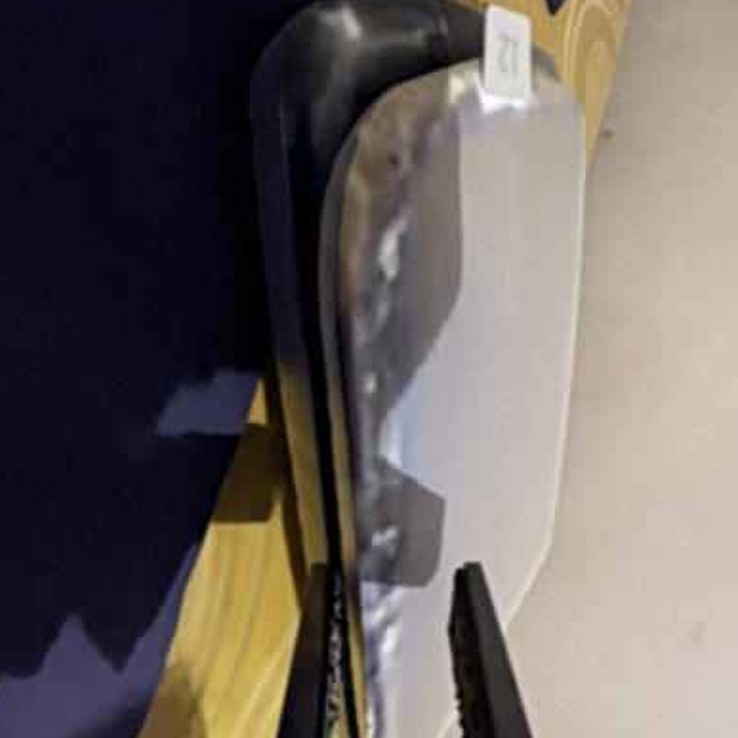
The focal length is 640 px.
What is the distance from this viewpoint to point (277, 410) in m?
0.165

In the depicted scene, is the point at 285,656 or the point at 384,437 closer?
the point at 384,437

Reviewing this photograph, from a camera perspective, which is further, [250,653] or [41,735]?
[250,653]

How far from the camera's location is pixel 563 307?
0.232 m

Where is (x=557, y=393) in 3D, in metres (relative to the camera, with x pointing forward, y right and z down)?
(0.255, 0.078, 0.010)

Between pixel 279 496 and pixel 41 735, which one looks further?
pixel 279 496

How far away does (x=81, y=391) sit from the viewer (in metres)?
0.104

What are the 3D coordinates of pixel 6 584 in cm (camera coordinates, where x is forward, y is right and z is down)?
(9.5, -6.4, 3.7)

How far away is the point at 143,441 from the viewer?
0.119 m

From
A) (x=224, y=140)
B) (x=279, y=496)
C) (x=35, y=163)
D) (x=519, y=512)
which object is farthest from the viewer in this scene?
(x=519, y=512)

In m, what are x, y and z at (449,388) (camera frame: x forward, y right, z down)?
(0.139, 0.018, 0.004)

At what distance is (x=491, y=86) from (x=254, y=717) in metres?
0.195

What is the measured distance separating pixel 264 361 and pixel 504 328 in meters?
0.065

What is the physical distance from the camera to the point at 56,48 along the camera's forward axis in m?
0.085

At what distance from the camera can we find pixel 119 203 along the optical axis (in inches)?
4.06

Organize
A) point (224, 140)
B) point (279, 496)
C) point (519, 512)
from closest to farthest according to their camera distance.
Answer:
point (224, 140)
point (279, 496)
point (519, 512)

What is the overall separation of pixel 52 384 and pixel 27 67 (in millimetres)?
52

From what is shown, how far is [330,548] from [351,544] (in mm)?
22

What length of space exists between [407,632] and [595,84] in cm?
36.0

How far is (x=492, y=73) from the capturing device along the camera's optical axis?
13.7 cm

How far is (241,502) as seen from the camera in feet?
0.521

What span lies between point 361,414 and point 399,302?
21 mm

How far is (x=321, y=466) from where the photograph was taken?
0.452 ft
